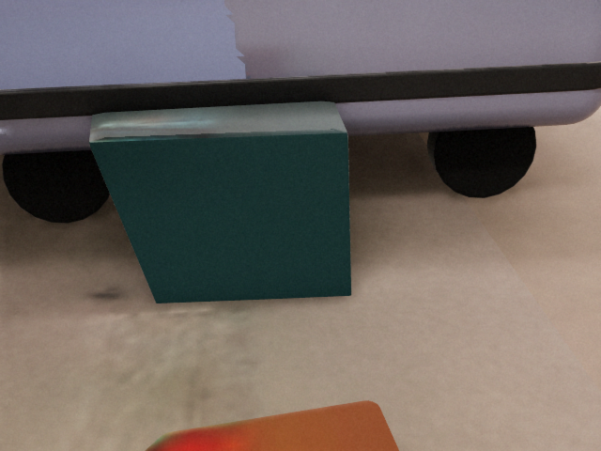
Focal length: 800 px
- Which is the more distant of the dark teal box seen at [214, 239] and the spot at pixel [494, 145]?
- The spot at pixel [494, 145].
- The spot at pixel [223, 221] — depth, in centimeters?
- 72.2cm.
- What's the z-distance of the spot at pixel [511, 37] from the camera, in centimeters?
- 79.0cm.
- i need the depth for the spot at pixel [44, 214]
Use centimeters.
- 89.2cm.
